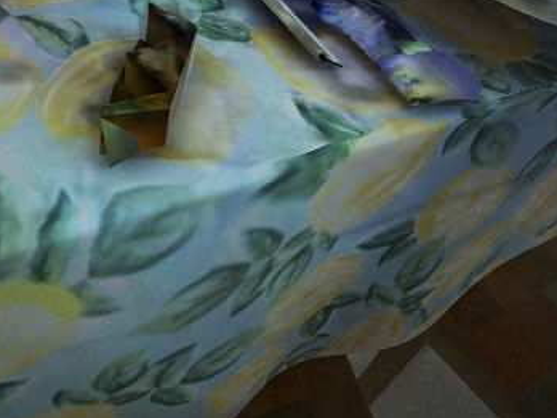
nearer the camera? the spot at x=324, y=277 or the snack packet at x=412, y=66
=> the snack packet at x=412, y=66
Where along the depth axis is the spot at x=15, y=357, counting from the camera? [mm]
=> 232 millimetres
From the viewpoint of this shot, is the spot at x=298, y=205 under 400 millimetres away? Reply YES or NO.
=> YES
